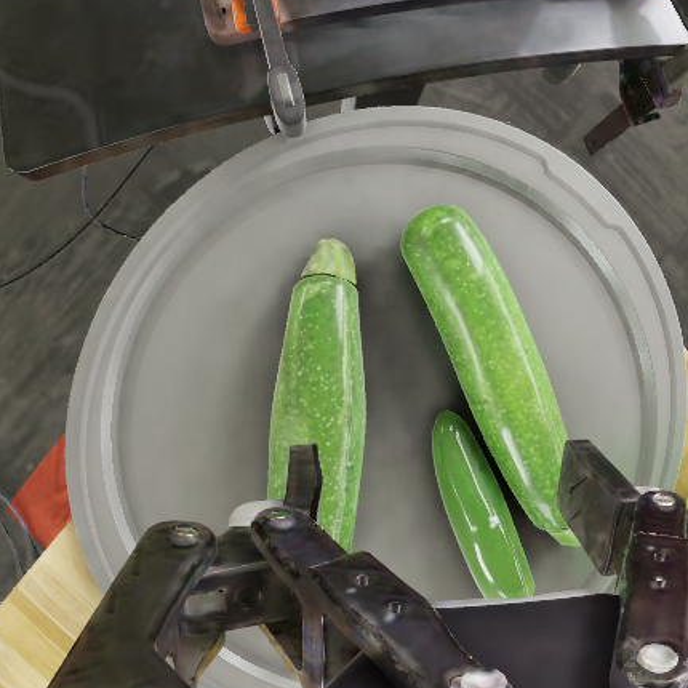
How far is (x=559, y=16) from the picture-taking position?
1.049 feet

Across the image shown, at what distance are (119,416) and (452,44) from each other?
276 millimetres

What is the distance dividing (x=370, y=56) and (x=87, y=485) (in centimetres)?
27.9

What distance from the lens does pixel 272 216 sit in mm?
313

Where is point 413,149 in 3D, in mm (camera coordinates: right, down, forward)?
(37, -102, 311)

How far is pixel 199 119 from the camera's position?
1.016 ft

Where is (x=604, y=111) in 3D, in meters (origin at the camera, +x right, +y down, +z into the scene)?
(0.529, -0.465, 1.104)

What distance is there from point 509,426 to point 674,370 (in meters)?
0.118

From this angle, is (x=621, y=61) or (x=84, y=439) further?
(x=621, y=61)

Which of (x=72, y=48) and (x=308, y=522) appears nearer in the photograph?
(x=308, y=522)

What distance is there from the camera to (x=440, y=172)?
317mm

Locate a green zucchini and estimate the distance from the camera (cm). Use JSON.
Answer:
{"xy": [528, 445], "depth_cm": 27.7}

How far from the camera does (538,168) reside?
313 mm

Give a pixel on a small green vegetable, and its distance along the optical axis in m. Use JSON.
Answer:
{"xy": [508, 580], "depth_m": 0.286}

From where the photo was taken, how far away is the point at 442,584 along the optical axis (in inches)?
12.36

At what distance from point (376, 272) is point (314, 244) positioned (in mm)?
35

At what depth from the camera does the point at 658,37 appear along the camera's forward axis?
0.323 meters

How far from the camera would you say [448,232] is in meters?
0.275
